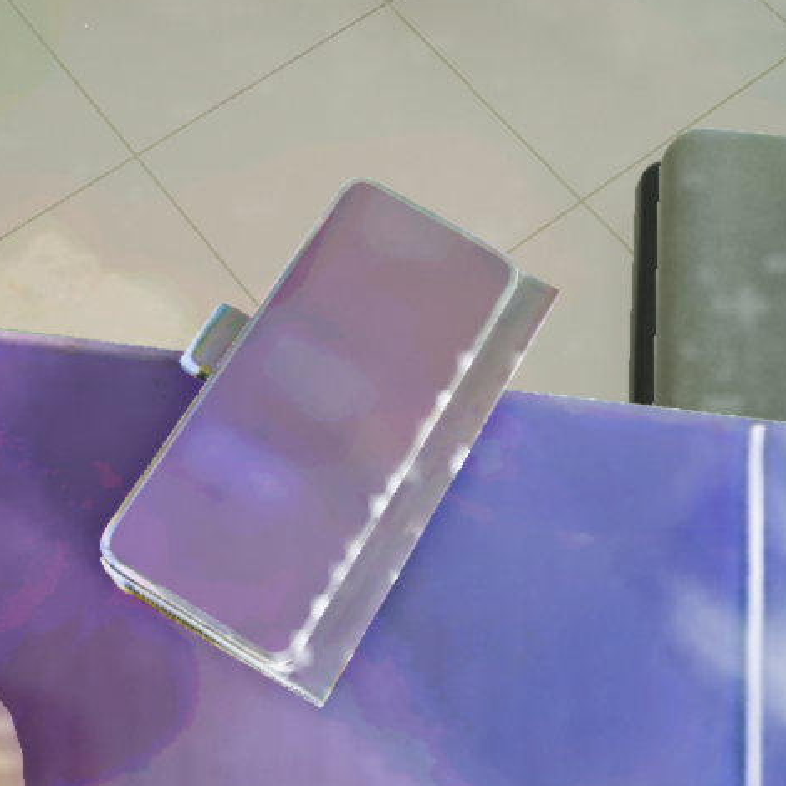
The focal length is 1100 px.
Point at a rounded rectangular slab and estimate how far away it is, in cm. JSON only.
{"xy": [223, 519], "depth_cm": 35.4}
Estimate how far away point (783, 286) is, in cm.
102.0
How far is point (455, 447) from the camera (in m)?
0.379
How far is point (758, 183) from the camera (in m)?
1.063
